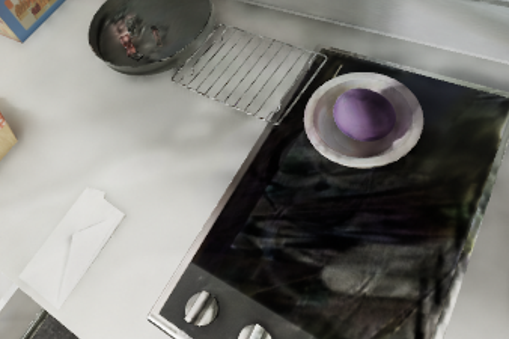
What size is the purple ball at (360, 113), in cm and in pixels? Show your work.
Physical size ≈ 8.5 cm
Edges: (336, 101), (392, 129)
Size in pixels = sqrt((392 - 336)^2 + (129 - 101)^2) = 63 px
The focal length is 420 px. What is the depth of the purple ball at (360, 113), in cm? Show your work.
Distance from the camera = focal length * physical size / size in pixels = 420 * 8.5 / 63 = 56.7 cm
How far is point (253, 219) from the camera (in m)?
0.583
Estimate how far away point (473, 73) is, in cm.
63.5
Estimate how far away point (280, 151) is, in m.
0.631
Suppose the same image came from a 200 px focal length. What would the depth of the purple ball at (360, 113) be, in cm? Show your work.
Distance from the camera = focal length * physical size / size in pixels = 200 * 8.5 / 63 = 27.0 cm
